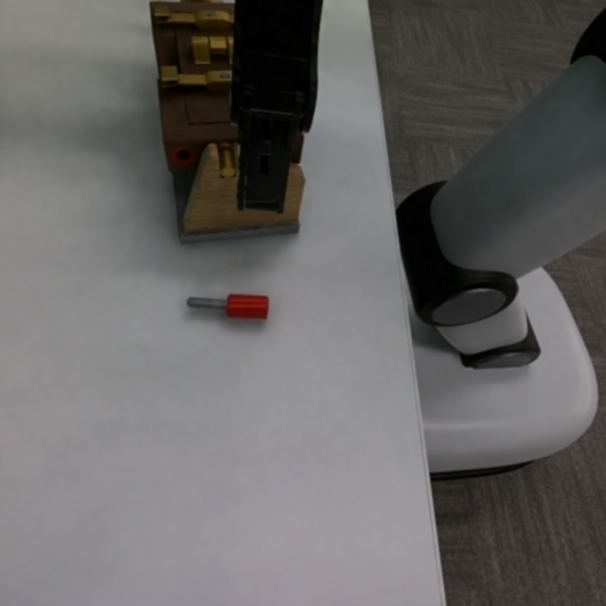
Q1. What's the spatial distance between the lock pin at (239, 310) and the surface at (302, 302)?
Options: 23 mm | 50 mm | 33 mm
A1. 50 mm

Q2. The lock pin at (239, 310) — depth?
Options: 71 mm | 141 mm | 280 mm
A2. 280 mm

Q3. Please report the distance between the lens and the surface at (302, 302).
Options: 460 mm | 305 mm | 692 mm
A3. 305 mm

Q4. Based on this photo, what's the distance between the surface at (103, 84) and the surface at (558, 242)?
Options: 506 mm | 292 mm
A4. 506 mm

Q5. Is the distance from the camera to the surface at (16, 416) smaller than the distance from the camera to the surface at (103, 84)?
Options: No | Yes
A5. Yes

Q6. Which is at a greater distance from the camera, the surface at (7, 102) or the surface at (27, 429)?
Options: the surface at (7, 102) | the surface at (27, 429)
A6. the surface at (7, 102)

Q7. Distance of the surface at (532, 352) from the lens?
Options: 774 mm | 1093 mm
A7. 774 mm

Q8. How far off is the surface at (558, 242) from whoever took this picture?
Options: 273 mm | 88 mm | 482 mm | 155 mm
A8. 482 mm

